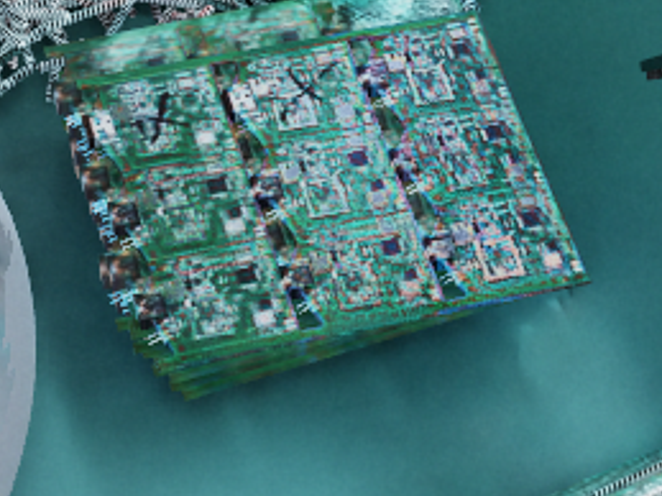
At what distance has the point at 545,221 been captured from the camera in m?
1.11

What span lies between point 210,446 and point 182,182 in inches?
4.34

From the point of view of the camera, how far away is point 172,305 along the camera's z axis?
1076mm

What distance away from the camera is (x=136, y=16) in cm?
126.8

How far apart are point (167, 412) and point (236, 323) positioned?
7.3 centimetres

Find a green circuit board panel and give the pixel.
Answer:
(348, 3)

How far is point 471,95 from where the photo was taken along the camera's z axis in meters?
1.15

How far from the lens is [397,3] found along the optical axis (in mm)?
1193

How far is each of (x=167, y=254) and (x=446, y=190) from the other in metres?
0.12

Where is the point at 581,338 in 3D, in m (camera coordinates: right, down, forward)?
(0.109, 0.040, 1.154)

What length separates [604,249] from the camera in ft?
3.89

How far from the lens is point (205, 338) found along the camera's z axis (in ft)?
3.50

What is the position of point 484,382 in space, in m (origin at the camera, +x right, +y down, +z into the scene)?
(0.066, 0.058, 1.138)

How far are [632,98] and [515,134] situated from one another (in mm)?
126

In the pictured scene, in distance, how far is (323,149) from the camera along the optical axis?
44.48 inches
